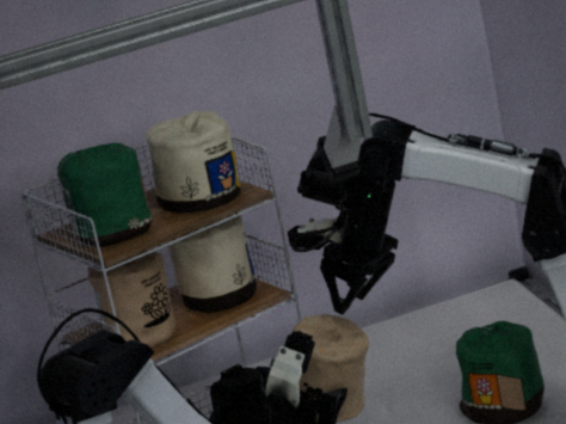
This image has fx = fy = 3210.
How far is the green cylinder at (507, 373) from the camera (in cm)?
481.5
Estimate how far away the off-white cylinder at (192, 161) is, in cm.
481.5
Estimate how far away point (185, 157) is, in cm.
456.5
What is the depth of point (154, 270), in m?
4.58
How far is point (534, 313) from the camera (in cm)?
510.3
